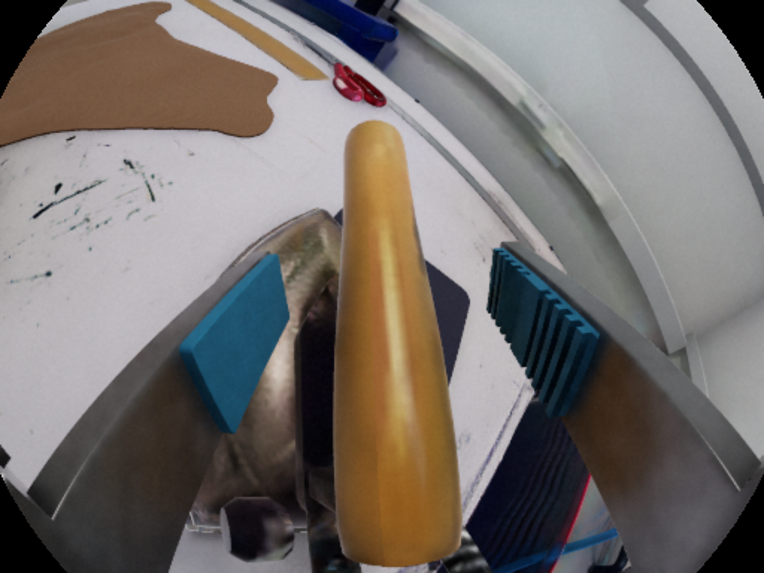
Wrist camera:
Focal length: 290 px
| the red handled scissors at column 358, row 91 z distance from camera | 35.1 cm |
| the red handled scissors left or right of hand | left |
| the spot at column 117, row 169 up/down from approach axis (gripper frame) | 5.5 cm up |
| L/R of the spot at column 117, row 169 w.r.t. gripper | left |
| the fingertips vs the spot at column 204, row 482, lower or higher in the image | higher |
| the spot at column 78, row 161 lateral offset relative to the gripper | 24.9 cm left |
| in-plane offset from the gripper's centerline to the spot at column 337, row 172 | 4.3 cm left, 2.4 cm up |
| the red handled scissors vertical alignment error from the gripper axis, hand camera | 13.9 cm up |
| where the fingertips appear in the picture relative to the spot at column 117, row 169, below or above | below |
